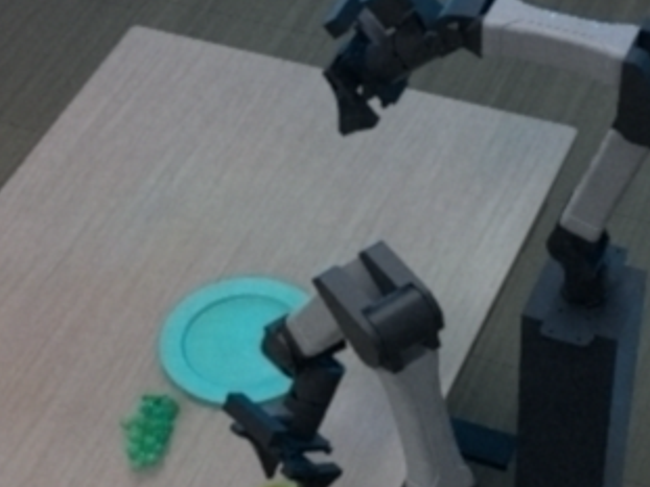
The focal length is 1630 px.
So how far away from us is the surface at 159,74 in this picture in feet? 9.4 ft
Would you say the surface at 124,210 lies more than 3.6 ft from where the camera is? True or false? true
Is the gap between the camera and the surface at 402,274 smaller than 3 ft? True or false? false
